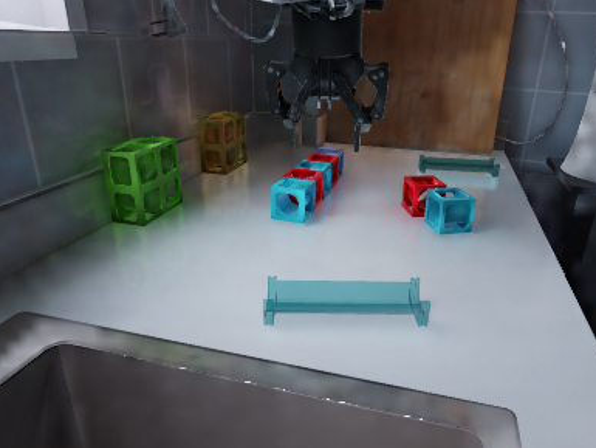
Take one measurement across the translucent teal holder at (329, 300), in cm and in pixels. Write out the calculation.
Actual size ≈ 13.6 cm
Endpoints: (263, 300), (430, 302)
Size in the image = √((430 − 263)² + (302 − 300)²) = 167 px
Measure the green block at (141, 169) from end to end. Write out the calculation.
Actual size ≈ 11.0 cm
Endpoints: (137, 137), (150, 221)
Size in the image = √((150 − 137)² + (221 − 137)²) = 85 px
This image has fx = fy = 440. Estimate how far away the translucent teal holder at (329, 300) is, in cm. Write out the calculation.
Distance = focal length × actual size ÷ size in the image = 440 × 13.6 ÷ 167 = 35.8 cm
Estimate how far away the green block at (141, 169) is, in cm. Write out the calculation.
Distance = focal length × actual size ÷ size in the image = 440 × 11.0 ÷ 85 = 56.9 cm
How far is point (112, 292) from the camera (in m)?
0.405
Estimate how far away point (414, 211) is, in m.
0.597
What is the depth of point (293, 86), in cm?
93.2
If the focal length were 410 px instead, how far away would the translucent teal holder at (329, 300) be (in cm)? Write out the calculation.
Distance = focal length × actual size ÷ size in the image = 410 × 13.6 ÷ 167 = 33.4 cm
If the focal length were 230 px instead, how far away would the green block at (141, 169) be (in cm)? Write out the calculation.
Distance = focal length × actual size ÷ size in the image = 230 × 11.0 ÷ 85 = 29.8 cm
